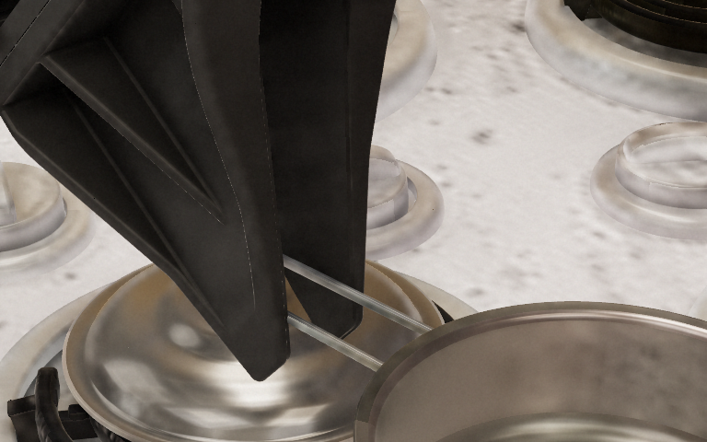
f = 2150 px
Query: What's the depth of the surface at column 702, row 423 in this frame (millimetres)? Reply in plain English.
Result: The estimated depth of the surface at column 702, row 423 from the camera is 437 mm.
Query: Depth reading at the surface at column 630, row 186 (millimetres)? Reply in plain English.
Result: In this image, the depth of the surface at column 630, row 186 is roughly 584 mm.
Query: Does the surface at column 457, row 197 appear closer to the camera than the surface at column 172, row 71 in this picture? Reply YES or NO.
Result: NO
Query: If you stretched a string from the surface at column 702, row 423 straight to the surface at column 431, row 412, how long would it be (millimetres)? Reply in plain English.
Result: Measured in 3D, the distance from the surface at column 702, row 423 to the surface at column 431, row 412 is 56 mm.
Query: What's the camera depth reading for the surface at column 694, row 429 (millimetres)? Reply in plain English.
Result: The z-distance from the camera to the surface at column 694, row 429 is 438 mm.
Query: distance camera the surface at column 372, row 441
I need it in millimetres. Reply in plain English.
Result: Seen from the camera, the surface at column 372, row 441 lies at a depth of 391 mm.
